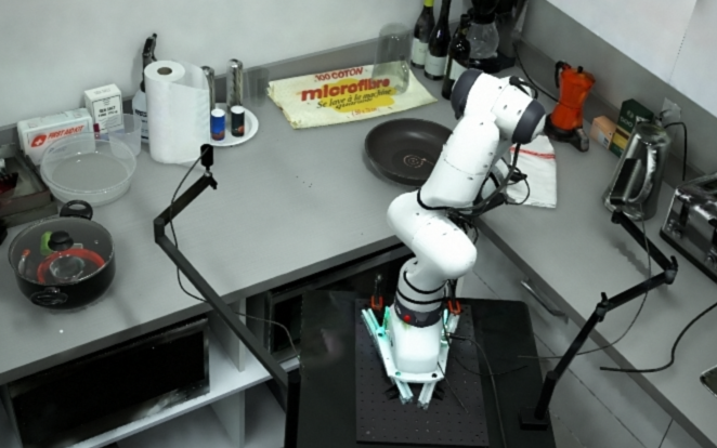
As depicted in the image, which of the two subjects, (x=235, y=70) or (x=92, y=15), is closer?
(x=92, y=15)

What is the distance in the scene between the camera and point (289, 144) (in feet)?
9.873

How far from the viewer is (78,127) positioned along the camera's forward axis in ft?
9.243

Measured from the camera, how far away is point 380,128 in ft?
9.942

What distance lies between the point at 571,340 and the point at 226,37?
1.381m

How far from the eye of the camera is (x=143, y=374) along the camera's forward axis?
257.5 cm

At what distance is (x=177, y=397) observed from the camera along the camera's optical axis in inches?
106.49

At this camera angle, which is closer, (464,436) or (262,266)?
(464,436)

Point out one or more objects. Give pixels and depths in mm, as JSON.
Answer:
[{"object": "printed dish cloth", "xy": [307, 107], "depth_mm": 3157}, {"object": "paper towel roll", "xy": [167, 122], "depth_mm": 2795}, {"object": "toaster", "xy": [714, 221], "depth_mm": 2601}, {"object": "wine bottle", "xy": [442, 29], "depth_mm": 3249}, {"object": "frosted plastic cup", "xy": [129, 133], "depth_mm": 2819}, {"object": "drawer", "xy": [575, 413], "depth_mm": 2744}]

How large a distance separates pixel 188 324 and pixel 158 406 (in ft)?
0.965

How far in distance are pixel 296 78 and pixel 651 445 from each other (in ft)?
5.251

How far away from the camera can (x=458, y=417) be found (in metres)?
2.291

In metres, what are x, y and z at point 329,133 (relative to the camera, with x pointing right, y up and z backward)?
(-0.090, 0.284, -3.071)

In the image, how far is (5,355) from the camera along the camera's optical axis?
2.285 metres

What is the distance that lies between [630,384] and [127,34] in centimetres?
170.4

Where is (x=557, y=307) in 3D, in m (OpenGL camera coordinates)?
(0.547, -0.231, -2.676)

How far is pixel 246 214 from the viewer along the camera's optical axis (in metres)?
2.739

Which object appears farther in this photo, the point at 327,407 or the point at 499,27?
the point at 499,27
